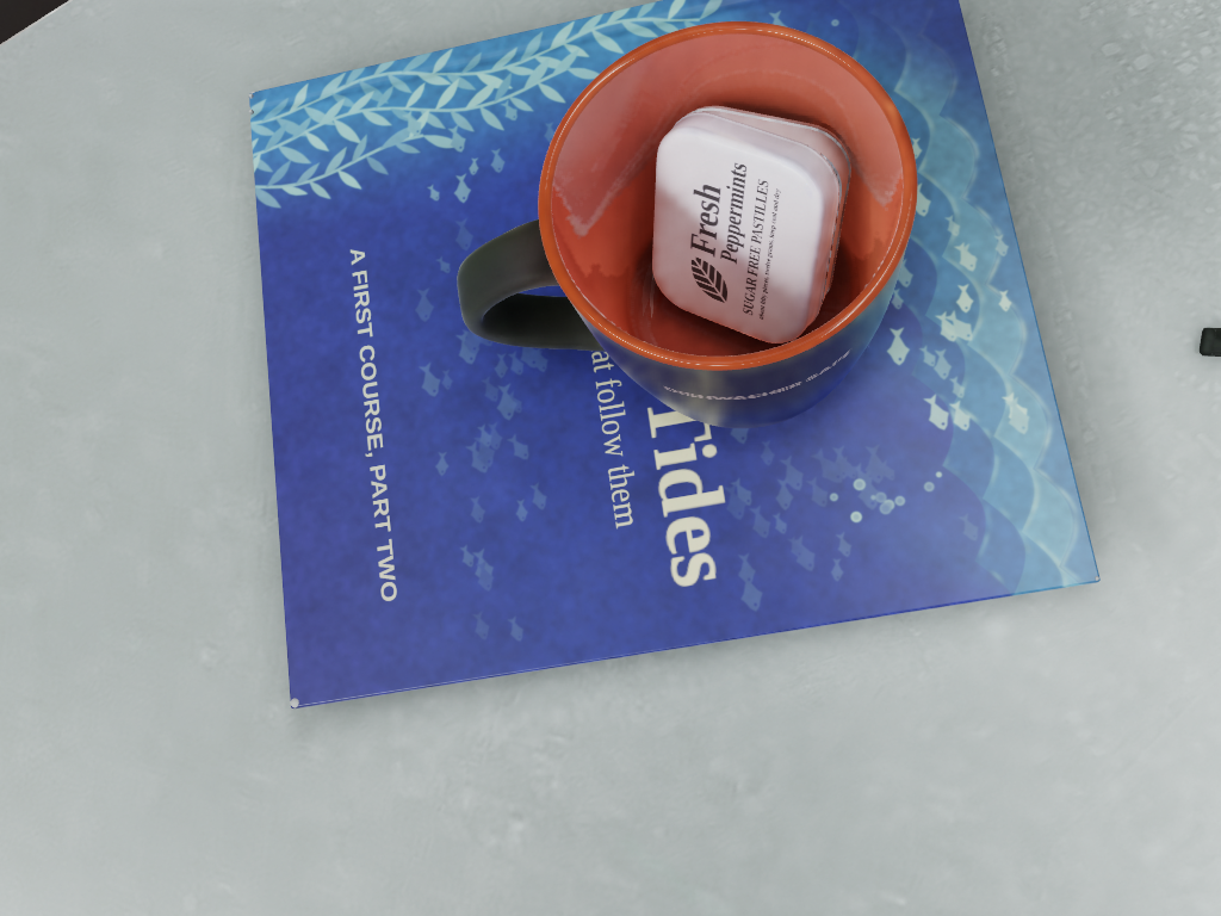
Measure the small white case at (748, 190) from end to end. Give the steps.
Actual size ≈ 6.0 cm
Edges: (724, 326), (763, 114)
Apparent size = √((763 - 724)² + (326 - 114)²) = 216 px
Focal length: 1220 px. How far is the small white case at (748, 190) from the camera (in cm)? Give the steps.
Distance = focal length × actual size / apparent size = 1220 × 6.0 / 216 = 33.9 cm
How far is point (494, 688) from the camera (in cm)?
38.8
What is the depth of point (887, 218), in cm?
30.2
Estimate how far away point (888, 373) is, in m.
0.357
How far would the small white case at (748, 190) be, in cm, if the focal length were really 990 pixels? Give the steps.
Distance = focal length × actual size / apparent size = 990 × 6.0 / 216 = 27.5 cm
